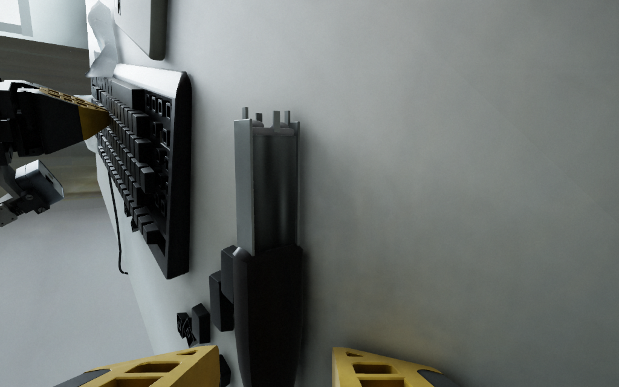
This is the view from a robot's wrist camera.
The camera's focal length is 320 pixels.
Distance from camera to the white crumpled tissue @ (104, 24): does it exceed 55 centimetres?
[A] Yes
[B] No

[B] No

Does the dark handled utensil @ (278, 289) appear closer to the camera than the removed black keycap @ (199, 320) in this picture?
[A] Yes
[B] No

[A] Yes

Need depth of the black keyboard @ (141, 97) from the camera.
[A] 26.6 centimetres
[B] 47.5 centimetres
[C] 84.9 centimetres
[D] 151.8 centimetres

[A] 26.6 centimetres

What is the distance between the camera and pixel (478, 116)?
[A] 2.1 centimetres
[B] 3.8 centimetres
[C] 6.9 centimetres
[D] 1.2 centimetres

[C] 6.9 centimetres

